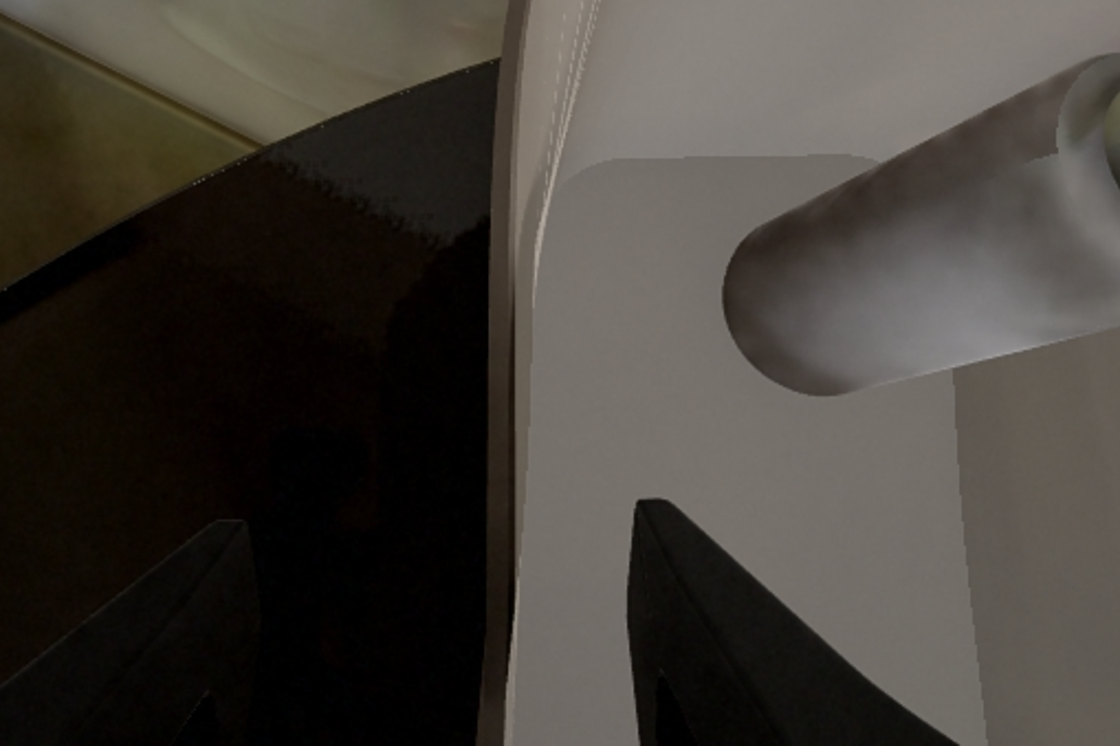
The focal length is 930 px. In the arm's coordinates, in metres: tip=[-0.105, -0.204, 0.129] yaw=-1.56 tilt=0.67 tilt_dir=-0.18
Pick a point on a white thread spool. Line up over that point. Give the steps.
White thread spool: at (936, 280)
Going straight down, the gripper lands at: (381, 505)
Error right in the picture ≈ 0.087 m
Error up in the picture ≈ 0.039 m
Picture right, in the arm's axes = (cos(yaw), sin(yaw)) = (cos(-1.56), sin(-1.56)) = (0.011, -1.000)
Picture up, in the arm's axes = (-sin(yaw), cos(yaw)) = (1.000, 0.011)
Move = error right · picture right + error up · picture up = 0.087 · (0.011, -1.000) + 0.039 · (1.000, 0.011) = (0.040, -0.087) m
New position = tip + move = (-0.105, -0.204) + (0.040, -0.087) = (-0.065, -0.291) m
Length of the move = √(0.040² + (-0.087)²) = 0.096 m
Lined up before moving (within 0.02 m)? 0.096 ≥ 0.02, so no
